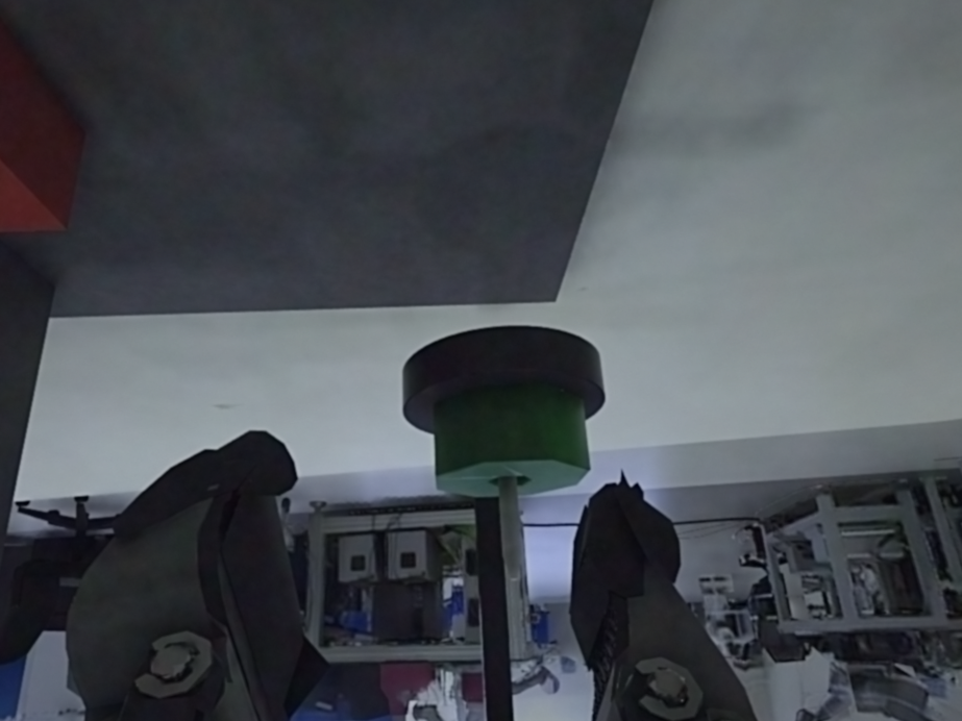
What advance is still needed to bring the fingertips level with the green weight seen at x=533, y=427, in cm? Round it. 2 centimeters
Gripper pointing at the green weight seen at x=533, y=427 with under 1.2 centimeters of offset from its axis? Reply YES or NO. NO
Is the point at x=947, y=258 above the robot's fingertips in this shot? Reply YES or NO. YES
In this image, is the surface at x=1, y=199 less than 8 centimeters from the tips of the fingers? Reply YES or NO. NO
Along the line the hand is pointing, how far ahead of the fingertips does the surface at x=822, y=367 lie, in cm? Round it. 20 centimeters
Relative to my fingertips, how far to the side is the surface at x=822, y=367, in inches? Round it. right 9 inches
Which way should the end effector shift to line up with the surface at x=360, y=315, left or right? left
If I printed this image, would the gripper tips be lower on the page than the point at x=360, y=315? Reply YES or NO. YES
